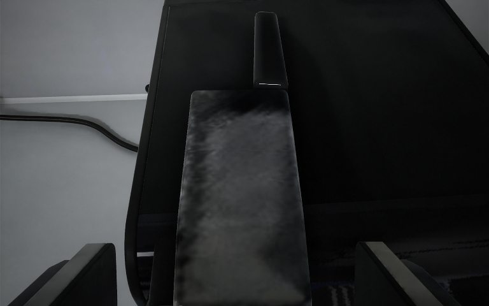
Work out how far left or right the spot at (372,185) is from the claw.
right: 4.9 cm
Give the fingertip-relative position of the spot at (269,94), gripper frame.
right: 1.2 cm, up: 4.7 cm, forward: 6.1 cm
alignment move for the spot at (473,122)?
right: 9.7 cm, up: 3.5 cm
Is the spot at (372,185) still farther away than 8 cm along the line the tool tip is pointing? Write 1 for yes and 0 for no.
0
